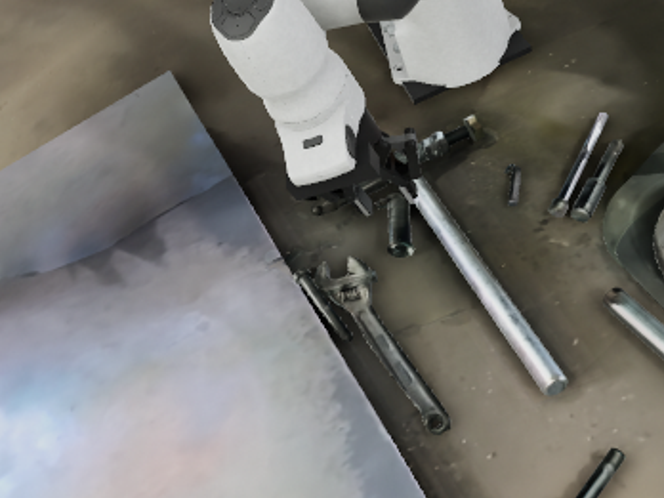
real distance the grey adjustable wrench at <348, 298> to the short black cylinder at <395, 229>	99mm.
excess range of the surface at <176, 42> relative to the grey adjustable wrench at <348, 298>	457mm.
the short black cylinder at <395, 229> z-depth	1111mm.
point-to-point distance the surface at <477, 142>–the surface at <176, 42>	611mm.
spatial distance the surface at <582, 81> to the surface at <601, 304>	340mm.
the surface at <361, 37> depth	1403mm.
